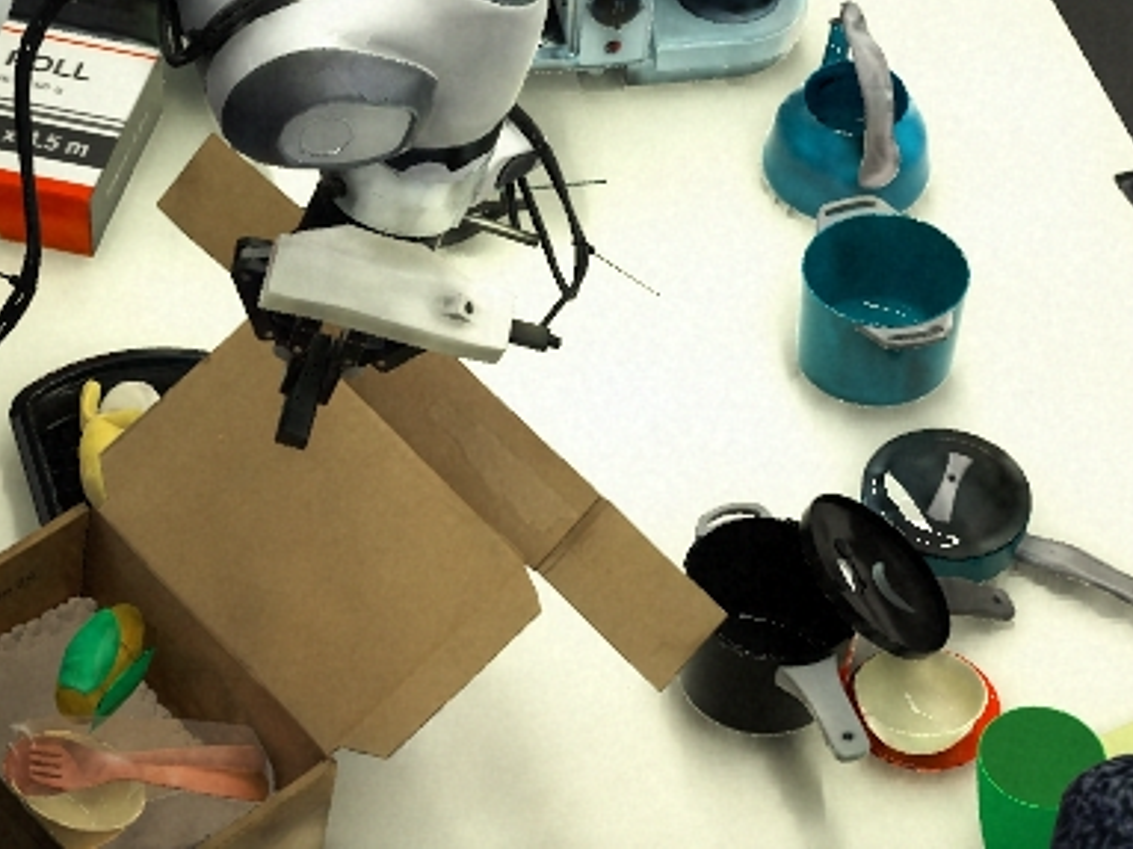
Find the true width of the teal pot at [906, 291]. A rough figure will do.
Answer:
0.1 m
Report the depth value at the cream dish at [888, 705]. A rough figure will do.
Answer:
2.4 m
